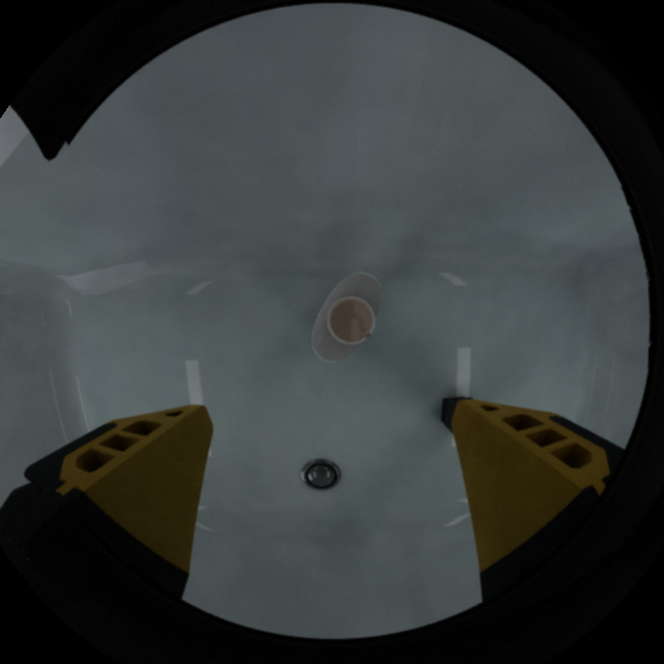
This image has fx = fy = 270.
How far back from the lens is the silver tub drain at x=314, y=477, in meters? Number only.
0.397

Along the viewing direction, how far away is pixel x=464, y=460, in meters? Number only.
0.084

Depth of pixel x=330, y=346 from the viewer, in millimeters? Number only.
198

